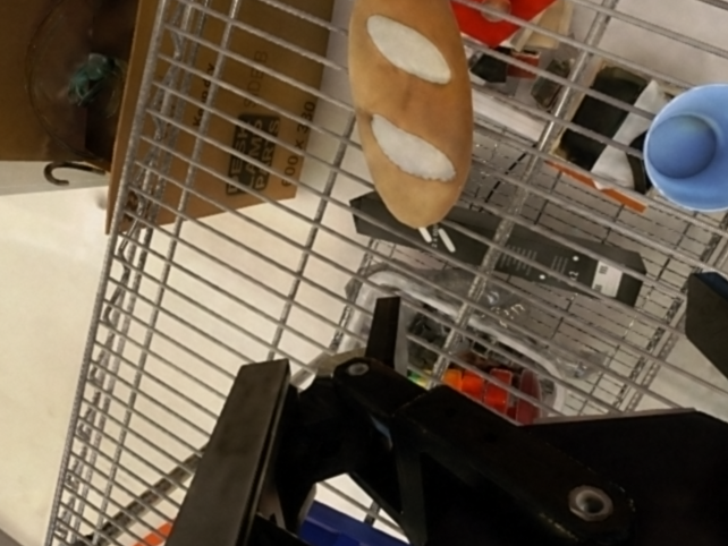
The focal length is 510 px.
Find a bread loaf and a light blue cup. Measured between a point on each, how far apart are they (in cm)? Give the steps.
Bread loaf: at (420, 23), depth ~ 25.1 cm
Light blue cup: at (692, 154), depth ~ 26.6 cm
Difference in the image plane ~ 15.4 cm
Depth difference = 26.6 - 25.1 = 1.5 cm
Distance = sqrt(difference in the image plane**2 + depth difference**2) = sqrt(15.4**2 + 1.5**2) = 15.5 cm
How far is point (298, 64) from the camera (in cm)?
100.5
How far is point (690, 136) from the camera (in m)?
0.265
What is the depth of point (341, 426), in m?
0.107
